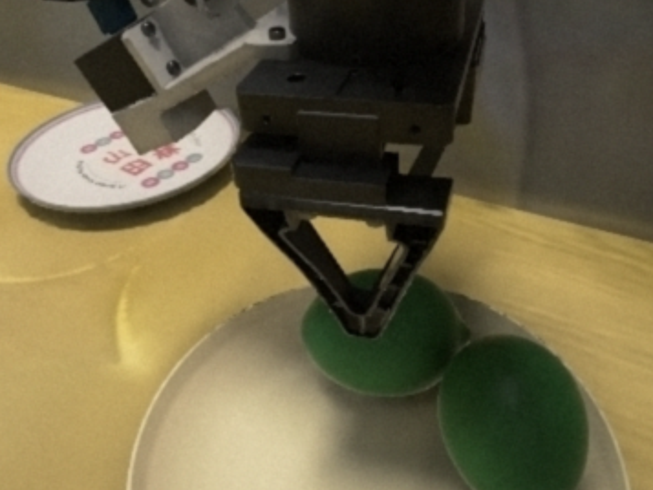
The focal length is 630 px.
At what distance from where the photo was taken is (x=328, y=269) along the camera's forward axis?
219 mm

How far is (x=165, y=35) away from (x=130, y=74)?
19 mm

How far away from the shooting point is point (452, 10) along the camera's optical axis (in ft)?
0.60

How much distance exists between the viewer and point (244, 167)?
182mm

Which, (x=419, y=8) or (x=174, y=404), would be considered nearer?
(x=419, y=8)

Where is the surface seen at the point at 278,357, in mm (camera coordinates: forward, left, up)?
(325, 24, -57)

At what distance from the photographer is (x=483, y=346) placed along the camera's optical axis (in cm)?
26.0

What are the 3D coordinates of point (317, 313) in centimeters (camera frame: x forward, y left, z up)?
(29.0, 0.4, -3.1)

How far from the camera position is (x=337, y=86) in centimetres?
17.6

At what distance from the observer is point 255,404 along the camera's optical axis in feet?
1.01

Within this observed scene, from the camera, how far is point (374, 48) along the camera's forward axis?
18.1 centimetres

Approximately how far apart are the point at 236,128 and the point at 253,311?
0.22 meters

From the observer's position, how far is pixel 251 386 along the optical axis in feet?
1.03

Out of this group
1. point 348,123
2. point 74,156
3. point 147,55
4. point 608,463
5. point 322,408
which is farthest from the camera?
point 74,156

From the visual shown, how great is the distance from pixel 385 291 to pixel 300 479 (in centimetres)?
10.8

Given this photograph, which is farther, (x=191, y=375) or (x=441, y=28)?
(x=191, y=375)

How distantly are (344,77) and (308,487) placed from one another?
7.12 inches
